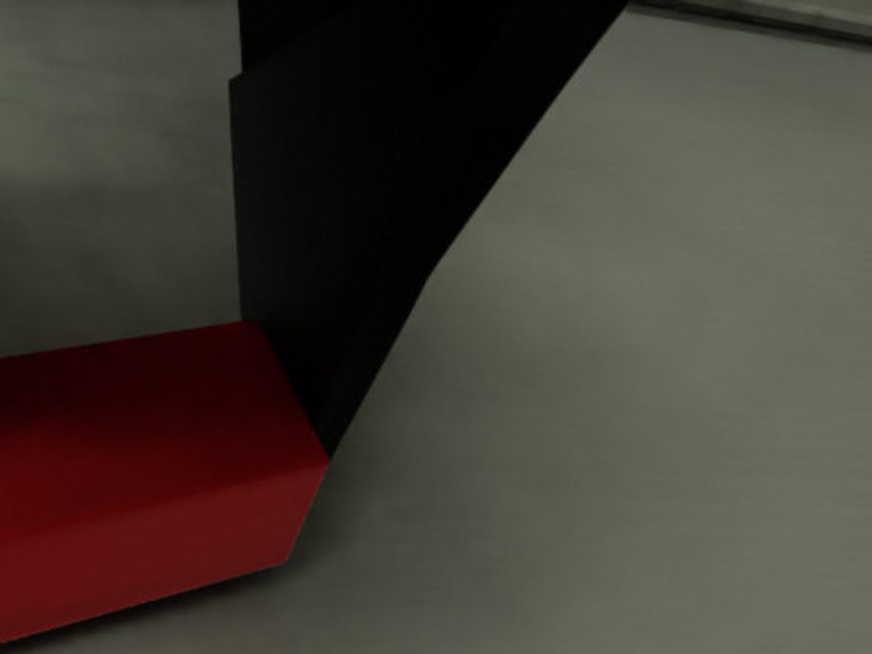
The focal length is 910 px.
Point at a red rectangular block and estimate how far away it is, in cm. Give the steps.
Location: (215, 416)
Edge pixels: (82, 345), (123, 608)
Apparent span = sqrt((123 - 82)^2 + (608 - 345)^2) = 266 px
True span: about 3.4 cm
Depth = focal length * true span / apparent span = 910 * 3.4 / 266 = 11.6 cm
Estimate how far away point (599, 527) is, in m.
0.156
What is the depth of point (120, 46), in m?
0.233
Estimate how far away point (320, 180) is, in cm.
10.6
